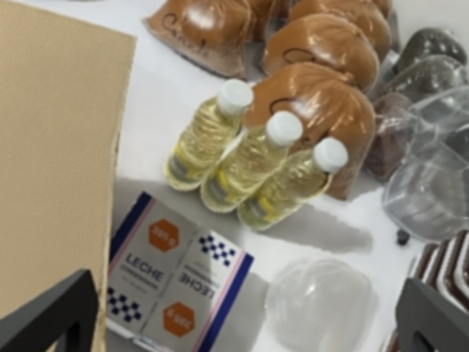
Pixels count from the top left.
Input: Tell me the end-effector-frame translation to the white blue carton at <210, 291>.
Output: Left 0.035 m / down 0.187 m / forward 0.186 m
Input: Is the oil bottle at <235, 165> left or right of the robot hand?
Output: Left
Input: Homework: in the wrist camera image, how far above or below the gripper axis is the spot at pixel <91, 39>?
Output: Up 0.034 m
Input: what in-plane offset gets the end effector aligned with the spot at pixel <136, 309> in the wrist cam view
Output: Left 0.094 m / down 0.177 m
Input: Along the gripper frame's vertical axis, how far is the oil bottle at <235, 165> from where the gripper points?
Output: Down 0.108 m
